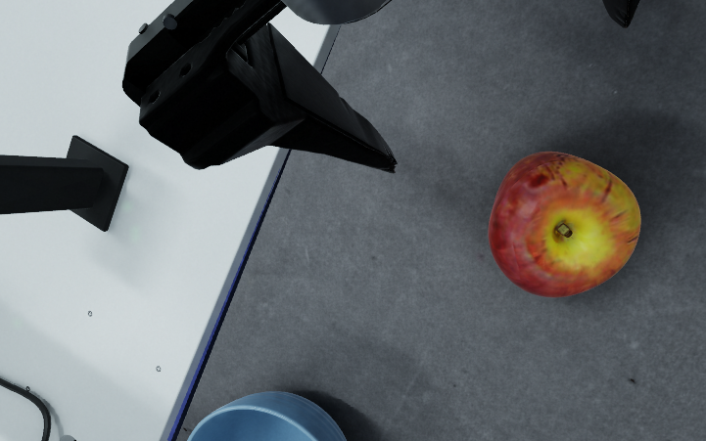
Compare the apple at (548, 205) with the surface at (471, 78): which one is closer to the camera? The apple at (548, 205)
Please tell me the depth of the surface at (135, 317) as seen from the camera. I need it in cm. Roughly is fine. 35 centimeters
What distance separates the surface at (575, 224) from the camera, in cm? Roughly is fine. 20 centimeters
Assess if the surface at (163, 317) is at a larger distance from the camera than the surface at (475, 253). Yes
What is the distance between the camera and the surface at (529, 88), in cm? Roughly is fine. 25 centimeters
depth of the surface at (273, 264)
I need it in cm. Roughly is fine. 31 centimeters
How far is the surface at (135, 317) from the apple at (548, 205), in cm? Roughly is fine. 32 centimeters
